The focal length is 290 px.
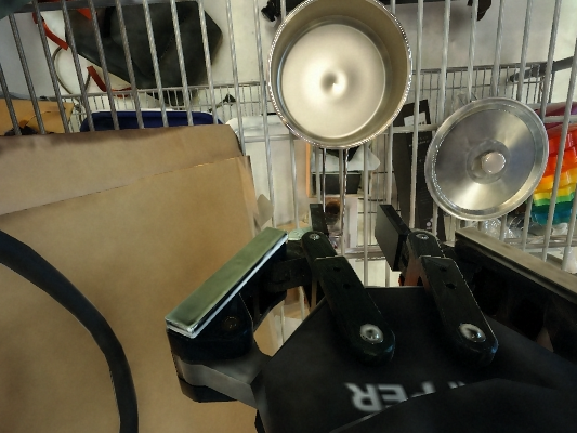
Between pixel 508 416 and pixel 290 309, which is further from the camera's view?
pixel 290 309

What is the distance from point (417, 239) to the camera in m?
0.121

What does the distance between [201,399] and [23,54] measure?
0.928 feet

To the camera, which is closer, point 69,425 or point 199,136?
point 69,425

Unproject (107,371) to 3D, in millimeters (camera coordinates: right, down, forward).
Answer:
(-82, 70, 132)

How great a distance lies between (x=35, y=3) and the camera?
21.2cm

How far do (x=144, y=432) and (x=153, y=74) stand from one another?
0.872 meters

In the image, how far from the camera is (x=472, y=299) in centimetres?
8.3

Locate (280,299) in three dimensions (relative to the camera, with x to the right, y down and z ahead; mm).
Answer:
(-3, 36, 125)

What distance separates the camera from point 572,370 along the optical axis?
0.069 m

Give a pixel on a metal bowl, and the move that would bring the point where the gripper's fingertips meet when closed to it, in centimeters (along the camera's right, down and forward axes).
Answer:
[344, 82], offset (0.8, -10.4, 4.9)

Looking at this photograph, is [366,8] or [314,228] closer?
[314,228]

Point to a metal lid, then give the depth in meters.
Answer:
[497, 172], 0.231 meters

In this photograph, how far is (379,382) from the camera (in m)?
0.067

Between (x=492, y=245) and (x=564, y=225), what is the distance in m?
0.785

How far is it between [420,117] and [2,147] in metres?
0.734

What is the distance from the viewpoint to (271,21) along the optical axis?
0.804 meters

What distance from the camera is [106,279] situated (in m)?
0.130

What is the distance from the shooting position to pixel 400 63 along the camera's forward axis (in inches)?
7.86
